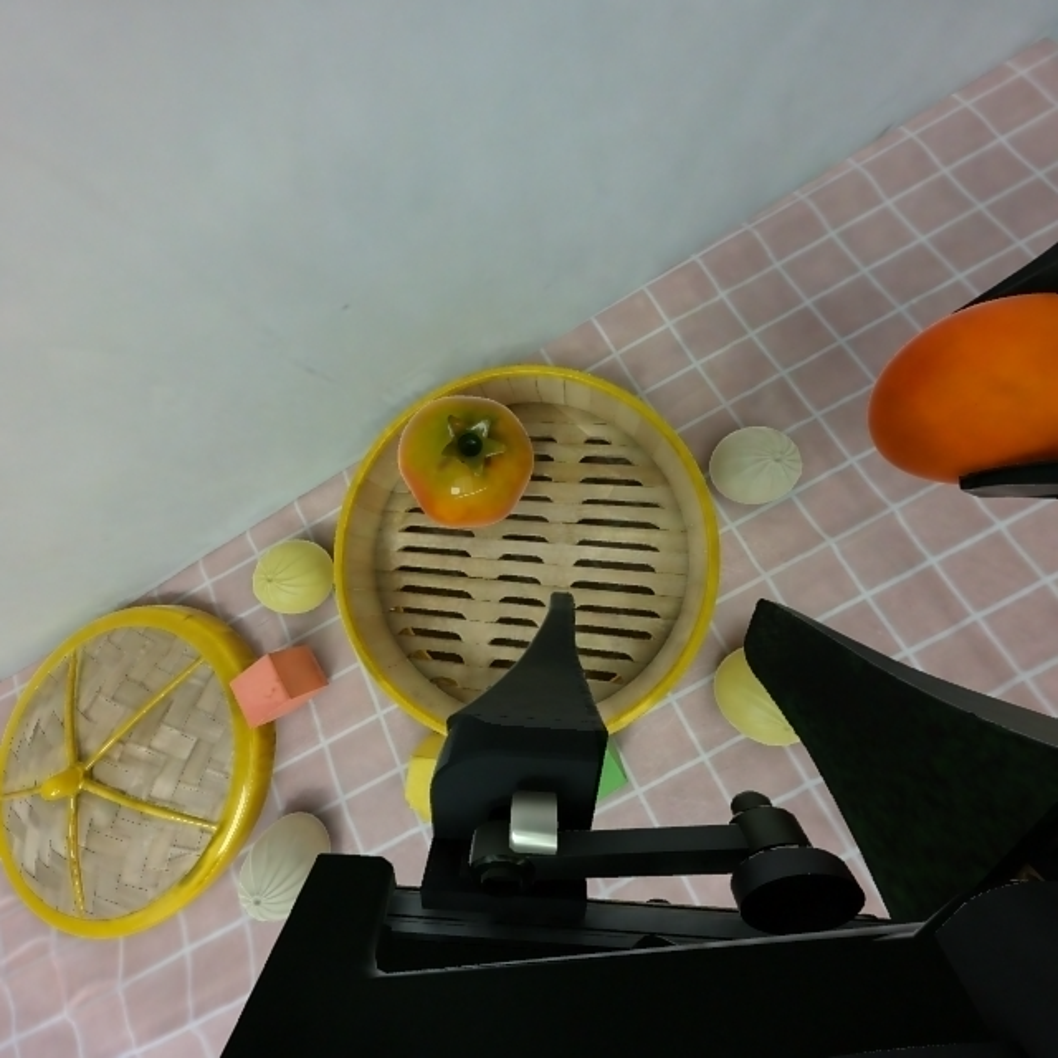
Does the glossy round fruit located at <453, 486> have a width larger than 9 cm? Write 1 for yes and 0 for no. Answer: 0
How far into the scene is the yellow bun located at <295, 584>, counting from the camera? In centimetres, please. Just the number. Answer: 23.9
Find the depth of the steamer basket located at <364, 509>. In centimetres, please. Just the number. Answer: 22.7
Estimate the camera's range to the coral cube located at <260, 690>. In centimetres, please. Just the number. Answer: 22.8
